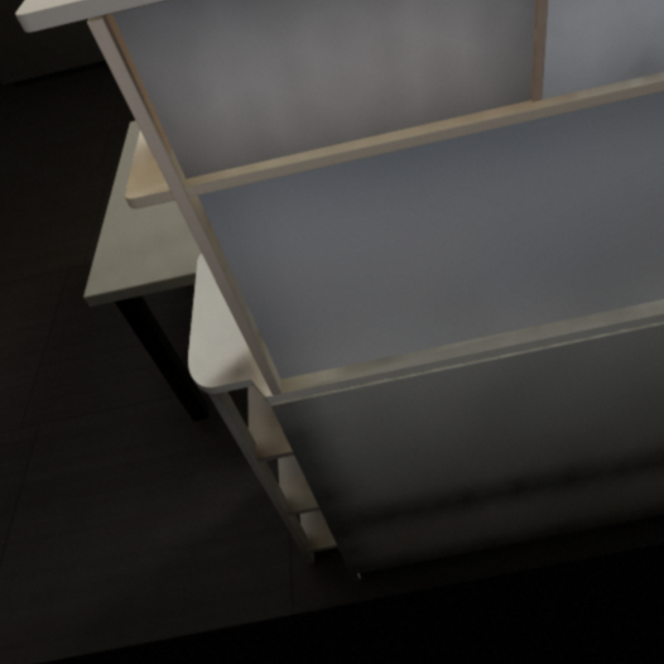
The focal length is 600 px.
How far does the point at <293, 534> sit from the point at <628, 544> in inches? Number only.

22.5

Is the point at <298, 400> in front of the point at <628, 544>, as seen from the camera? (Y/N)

Y

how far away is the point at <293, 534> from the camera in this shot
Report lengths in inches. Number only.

39.4

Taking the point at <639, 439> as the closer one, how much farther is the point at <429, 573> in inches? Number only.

9.3

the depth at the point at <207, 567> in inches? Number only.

44.4

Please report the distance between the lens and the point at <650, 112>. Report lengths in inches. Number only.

18.8

